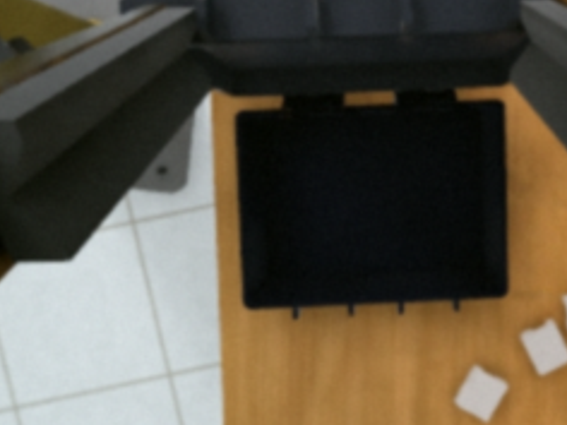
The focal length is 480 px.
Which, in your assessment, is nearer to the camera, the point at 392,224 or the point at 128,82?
the point at 128,82

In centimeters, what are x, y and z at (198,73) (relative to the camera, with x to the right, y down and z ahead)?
(-1.9, -3.4, 11.9)

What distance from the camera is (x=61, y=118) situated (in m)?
0.068

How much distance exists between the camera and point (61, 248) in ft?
0.228

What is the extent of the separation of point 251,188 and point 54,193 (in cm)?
16.2

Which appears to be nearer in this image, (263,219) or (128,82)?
(128,82)

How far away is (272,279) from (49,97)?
7.93 inches

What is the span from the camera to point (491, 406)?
9.82 inches

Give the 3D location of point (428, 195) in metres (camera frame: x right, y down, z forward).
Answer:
(0.076, -0.009, 0.240)

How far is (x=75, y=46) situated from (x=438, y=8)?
0.254 ft

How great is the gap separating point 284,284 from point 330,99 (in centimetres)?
9.8

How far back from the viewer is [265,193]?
0.256m

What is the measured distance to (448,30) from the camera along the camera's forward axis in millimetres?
107

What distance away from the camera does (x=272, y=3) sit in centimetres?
11.5

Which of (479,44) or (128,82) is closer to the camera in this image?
(128,82)

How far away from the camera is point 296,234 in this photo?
0.841 ft

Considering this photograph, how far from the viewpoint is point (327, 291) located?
0.762 feet
